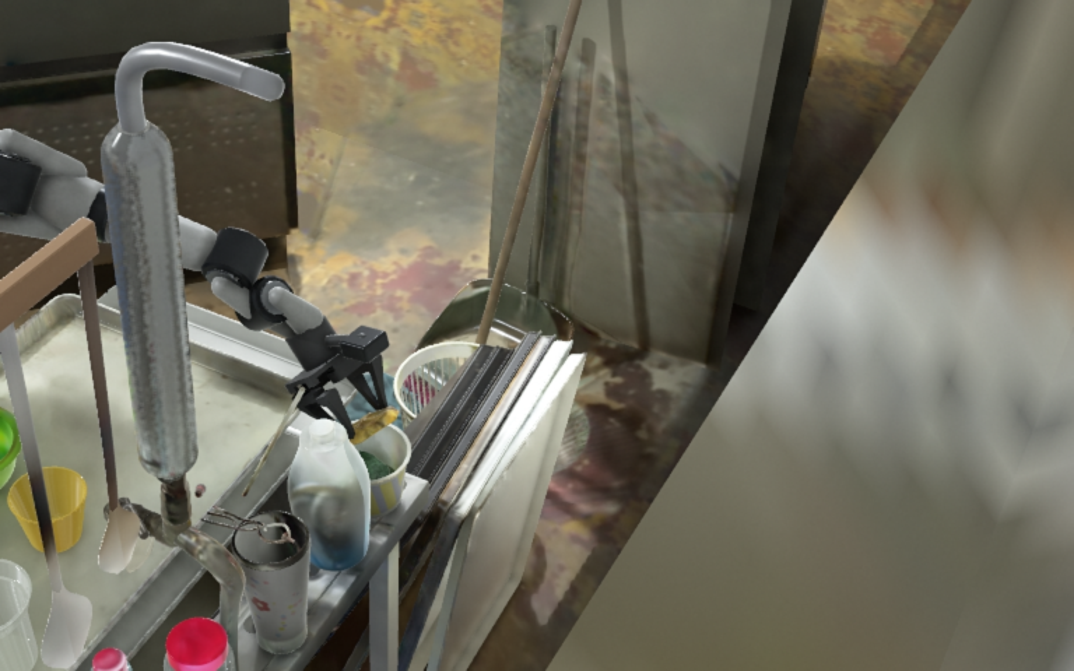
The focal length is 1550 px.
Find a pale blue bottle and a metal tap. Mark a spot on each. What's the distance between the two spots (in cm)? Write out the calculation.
Pale blue bottle: at (341, 501), depth ≈ 178.1 cm
Metal tap: at (175, 526), depth ≈ 164.6 cm
Gap in the image plane ≈ 16.1 cm
Depth gap = 178.1 − 164.6 = 13.5 cm
Straight-line distance = √(gap in the image plane² + depth gap²) = √(16.1² + 13.5²) = 21.0 cm
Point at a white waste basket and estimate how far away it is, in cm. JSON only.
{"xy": [470, 348], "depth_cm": 297.6}
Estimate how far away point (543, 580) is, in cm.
286.9
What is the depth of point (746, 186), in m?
3.02
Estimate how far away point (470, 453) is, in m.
2.26
